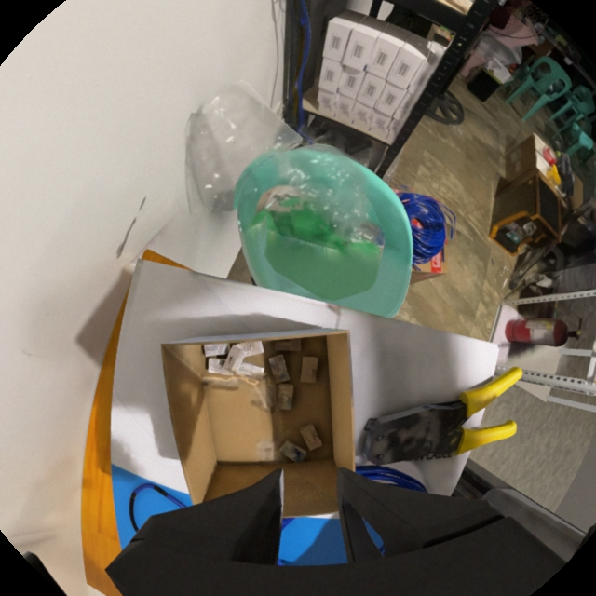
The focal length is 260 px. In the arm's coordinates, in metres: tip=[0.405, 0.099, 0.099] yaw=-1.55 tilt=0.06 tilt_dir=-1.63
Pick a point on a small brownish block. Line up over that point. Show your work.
Small brownish block: at (309, 362)
Spot straight below the gripper: (295, 401)
Error right in the image ≈ 0.011 m
Error up in the image ≈ 0.036 m
Image right, in the arm's axes = (cos(yaw), sin(yaw)) = (cos(-1.55), sin(-1.55)) = (0.021, -1.000)
Image up, in the arm's axes = (-sin(yaw), cos(yaw)) = (1.000, 0.021)
Move = error right × image right + error up × image up = 0.011 × (0.021, -1.000) + 0.036 × (1.000, 0.021) = (0.036, -0.010) m
Goal = tip + move = (0.405, 0.099) + (0.036, -0.010) = (0.441, 0.089) m
Length of the move = √(0.036² + (-0.010)²) = 0.037 m
Already lined up (within 0.02 m)? 0.037 ≥ 0.02, so no
